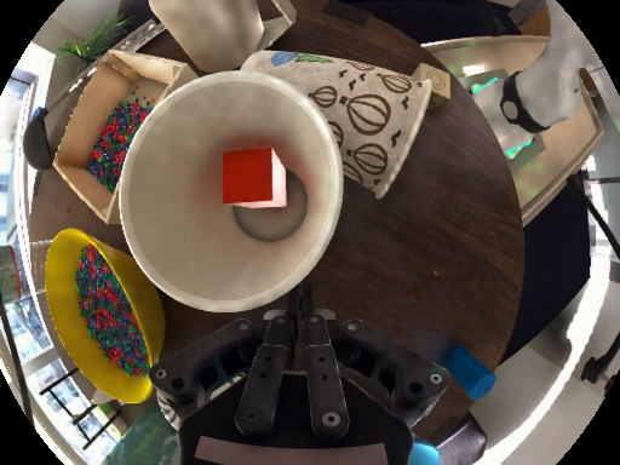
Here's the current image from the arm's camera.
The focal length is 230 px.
**How much more depth does the spot at pixel (x=161, y=418) have than the red block near (x=241, y=184)?**
The gap is 6 centimetres.

**How much more depth does the yellow bowl near (x=101, y=322) have than the wooden box near (x=78, y=144)?**
The gap is 3 centimetres.

**How much more depth does the spot at pixel (x=521, y=231) have than the spot at pixel (x=242, y=16)?**
The gap is 6 centimetres.

**How much more depth does the spot at pixel (x=158, y=425) have than the spot at pixel (x=246, y=193)?**
The gap is 5 centimetres.

**How much more depth does the spot at pixel (x=258, y=220) have than the paper cup near (x=206, y=247)?**
The gap is 6 centimetres.

**Measure the straight-line distance from the wooden box near (x=78, y=144) to the spot at pixel (x=521, y=231).**
Around 49 centimetres.

